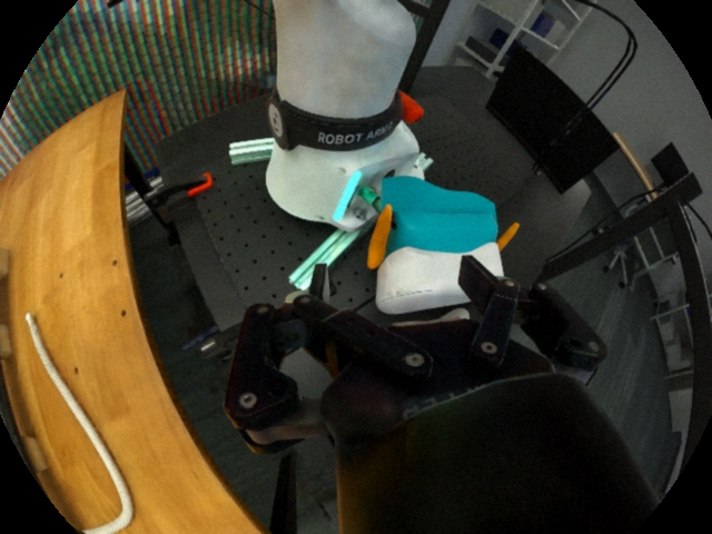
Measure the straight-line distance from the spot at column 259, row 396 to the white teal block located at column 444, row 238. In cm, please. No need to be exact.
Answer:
Roughly 24 centimetres.
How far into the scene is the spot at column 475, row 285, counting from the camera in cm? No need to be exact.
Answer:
The camera is 14 centimetres from the spot at column 475, row 285.
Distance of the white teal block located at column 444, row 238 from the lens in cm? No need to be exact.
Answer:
27 centimetres.
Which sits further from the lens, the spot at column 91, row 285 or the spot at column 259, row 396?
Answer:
My answer is the spot at column 91, row 285.
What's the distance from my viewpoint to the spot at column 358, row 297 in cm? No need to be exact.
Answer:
Roughly 32 centimetres.
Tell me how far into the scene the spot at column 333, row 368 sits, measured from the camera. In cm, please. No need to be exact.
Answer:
The camera is 10 centimetres from the spot at column 333, row 368.
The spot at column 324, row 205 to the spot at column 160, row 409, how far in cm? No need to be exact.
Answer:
That's roughly 32 centimetres.
